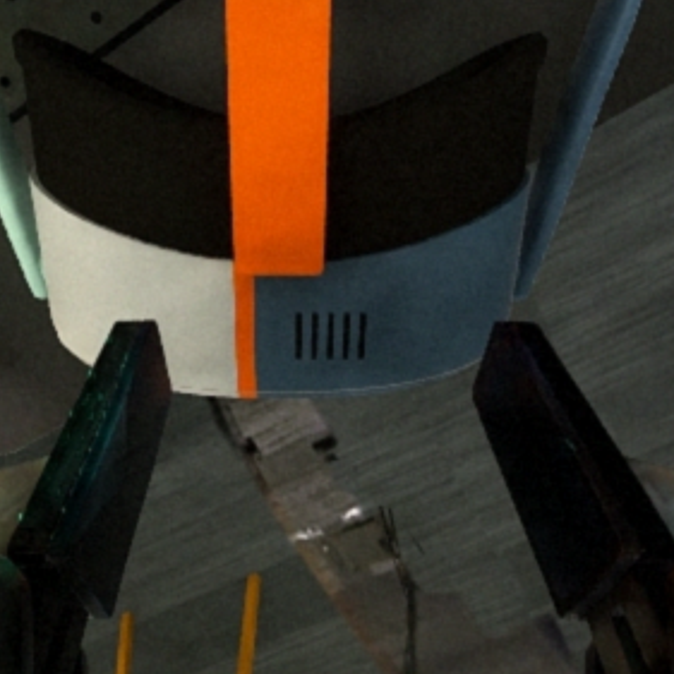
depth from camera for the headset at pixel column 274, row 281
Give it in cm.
13.8 centimetres

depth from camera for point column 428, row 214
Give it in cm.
13.7 centimetres

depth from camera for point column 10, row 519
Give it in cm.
5.7 centimetres

